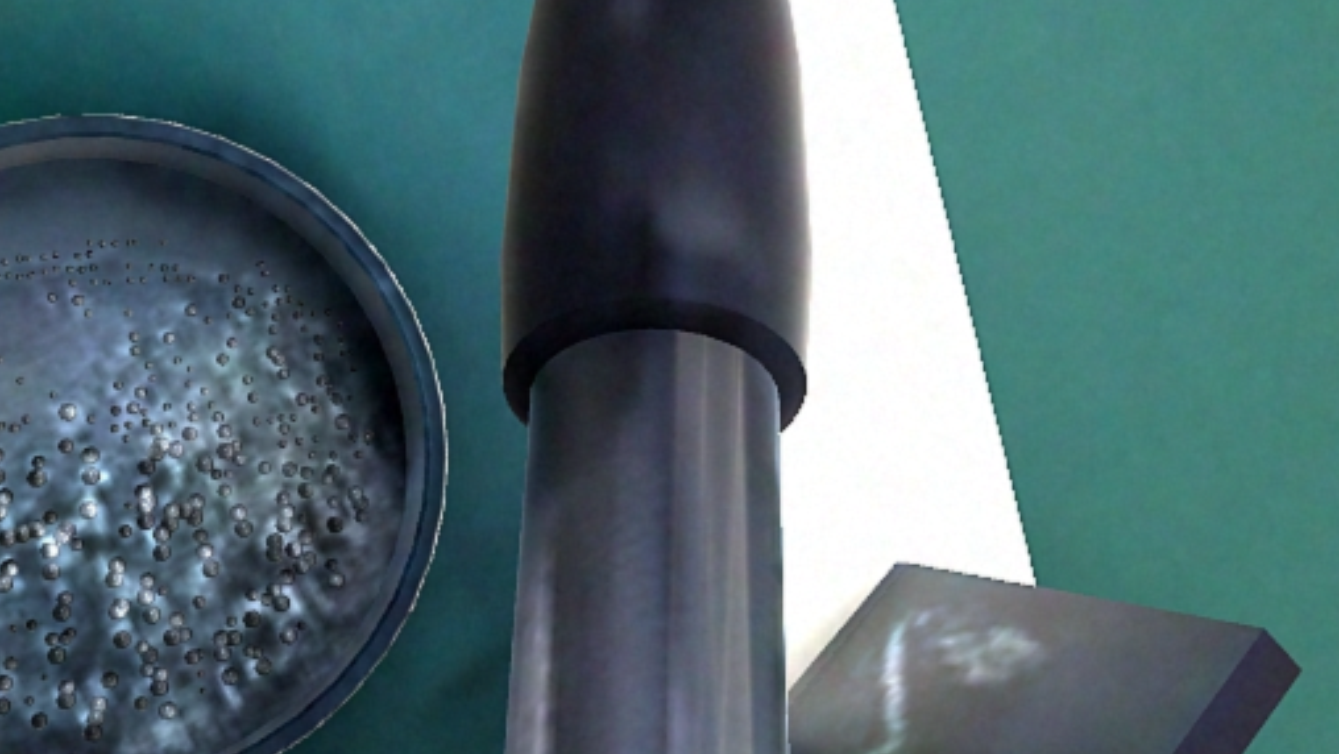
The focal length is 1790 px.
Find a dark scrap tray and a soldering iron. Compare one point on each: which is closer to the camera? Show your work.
Dark scrap tray: pixel (188, 481), depth ≈ 22.4 cm
Soldering iron: pixel (639, 193), depth ≈ 11.3 cm
Compare the depths: 11.3 < 22.4
Closer: soldering iron
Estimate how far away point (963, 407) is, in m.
0.266
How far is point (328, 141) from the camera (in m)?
0.239
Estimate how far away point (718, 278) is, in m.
0.111
